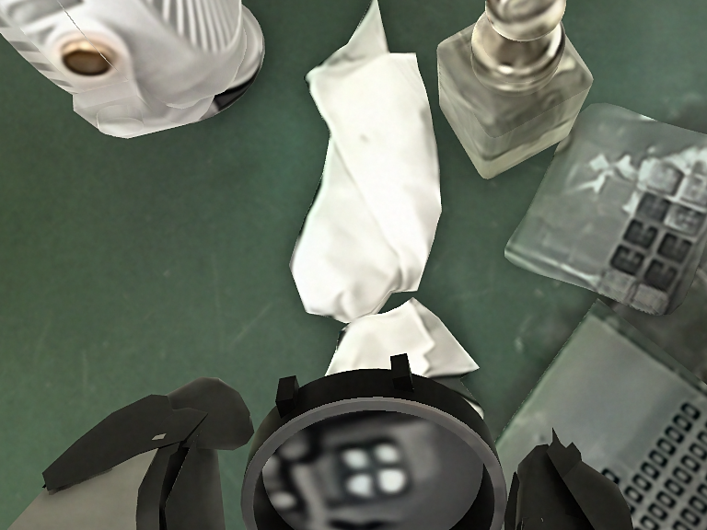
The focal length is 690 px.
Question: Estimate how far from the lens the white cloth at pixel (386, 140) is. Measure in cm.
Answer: 34.0 centimetres.

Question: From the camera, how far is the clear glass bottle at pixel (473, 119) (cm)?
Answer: 28.6 centimetres.

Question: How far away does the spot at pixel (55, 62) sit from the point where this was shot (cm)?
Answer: 21.7 centimetres.

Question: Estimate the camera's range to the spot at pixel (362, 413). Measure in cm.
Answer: 12.4 centimetres.

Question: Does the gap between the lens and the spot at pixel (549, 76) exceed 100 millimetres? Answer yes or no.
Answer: Yes.

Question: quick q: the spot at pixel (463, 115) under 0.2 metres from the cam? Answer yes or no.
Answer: No.

